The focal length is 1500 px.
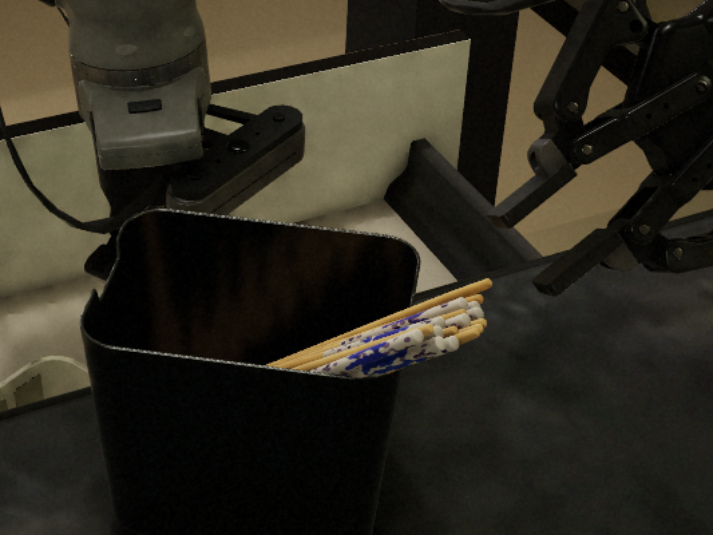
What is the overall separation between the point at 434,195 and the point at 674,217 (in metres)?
1.260

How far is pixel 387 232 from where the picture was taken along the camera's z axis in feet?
4.223

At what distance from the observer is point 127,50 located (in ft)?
3.024

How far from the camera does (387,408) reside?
67.4 centimetres

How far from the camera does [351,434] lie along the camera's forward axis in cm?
67.6

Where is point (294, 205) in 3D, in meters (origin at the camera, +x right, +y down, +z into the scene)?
(-0.052, -0.053, 1.283)

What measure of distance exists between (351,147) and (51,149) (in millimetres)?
267

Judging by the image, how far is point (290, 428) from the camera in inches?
26.70

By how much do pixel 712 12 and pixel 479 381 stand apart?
283mm

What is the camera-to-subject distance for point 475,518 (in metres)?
0.765

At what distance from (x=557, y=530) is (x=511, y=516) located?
2.4 cm

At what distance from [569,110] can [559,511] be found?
0.240m

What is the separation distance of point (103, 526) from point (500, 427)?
0.221 metres

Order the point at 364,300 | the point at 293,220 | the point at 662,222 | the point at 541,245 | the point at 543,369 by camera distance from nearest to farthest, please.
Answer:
the point at 662,222 < the point at 364,300 < the point at 543,369 < the point at 293,220 < the point at 541,245

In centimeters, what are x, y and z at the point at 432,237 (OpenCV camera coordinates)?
(6.4, -2.5, 126.6)

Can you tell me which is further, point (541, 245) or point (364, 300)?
point (541, 245)

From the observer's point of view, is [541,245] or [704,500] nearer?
[704,500]

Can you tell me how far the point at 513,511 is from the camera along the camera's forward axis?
2.525 ft

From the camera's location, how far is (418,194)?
1297 mm

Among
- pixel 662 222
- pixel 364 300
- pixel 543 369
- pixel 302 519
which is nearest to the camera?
pixel 662 222

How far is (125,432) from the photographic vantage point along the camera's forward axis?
2.280 feet

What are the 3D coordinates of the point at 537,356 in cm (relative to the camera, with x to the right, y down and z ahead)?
(10.4, 5.1, 86.9)

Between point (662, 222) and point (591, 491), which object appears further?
point (591, 491)
